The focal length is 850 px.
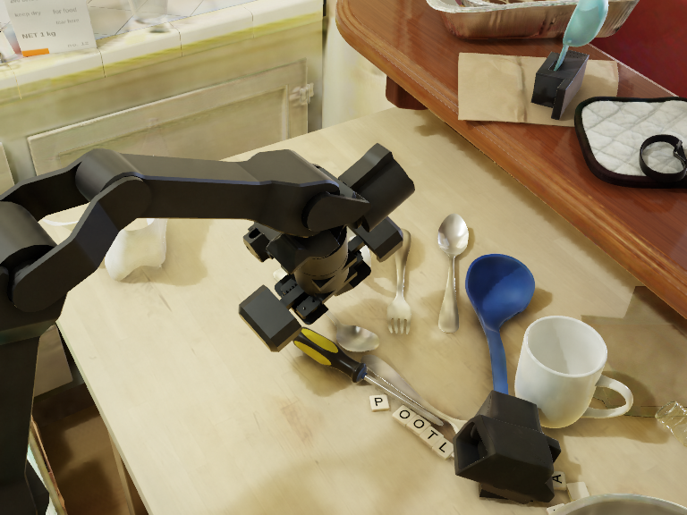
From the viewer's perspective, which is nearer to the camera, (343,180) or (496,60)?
(343,180)

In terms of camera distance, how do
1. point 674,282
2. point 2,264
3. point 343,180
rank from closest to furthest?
point 2,264, point 343,180, point 674,282

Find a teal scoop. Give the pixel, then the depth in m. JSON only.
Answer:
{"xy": [589, 15], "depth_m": 0.973}

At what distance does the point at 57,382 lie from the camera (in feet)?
6.091

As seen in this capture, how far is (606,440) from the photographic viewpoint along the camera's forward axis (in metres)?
0.884

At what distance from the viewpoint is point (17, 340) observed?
0.600 meters

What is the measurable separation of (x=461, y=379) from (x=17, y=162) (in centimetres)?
96.0

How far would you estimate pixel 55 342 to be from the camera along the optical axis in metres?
1.788

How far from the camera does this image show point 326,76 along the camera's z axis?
69.66 inches

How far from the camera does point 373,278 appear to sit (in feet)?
3.482

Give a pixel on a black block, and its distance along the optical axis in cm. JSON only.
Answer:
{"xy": [502, 425], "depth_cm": 81.3}

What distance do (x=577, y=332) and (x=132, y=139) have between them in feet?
3.348

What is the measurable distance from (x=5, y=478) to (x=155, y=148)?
1.059 m

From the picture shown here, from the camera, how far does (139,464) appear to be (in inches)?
33.38

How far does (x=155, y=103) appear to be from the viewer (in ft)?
5.201

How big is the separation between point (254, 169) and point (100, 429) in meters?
1.489

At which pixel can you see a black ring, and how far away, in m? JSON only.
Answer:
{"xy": [667, 139], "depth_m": 0.969}

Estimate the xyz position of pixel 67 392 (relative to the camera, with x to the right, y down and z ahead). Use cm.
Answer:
(-65.0, 31.7, 199.2)

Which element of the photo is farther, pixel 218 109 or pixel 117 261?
pixel 218 109

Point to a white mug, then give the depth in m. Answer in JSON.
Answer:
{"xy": [564, 379], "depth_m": 0.822}

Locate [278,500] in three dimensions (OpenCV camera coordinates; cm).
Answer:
(-6.3, 23.6, 82.1)
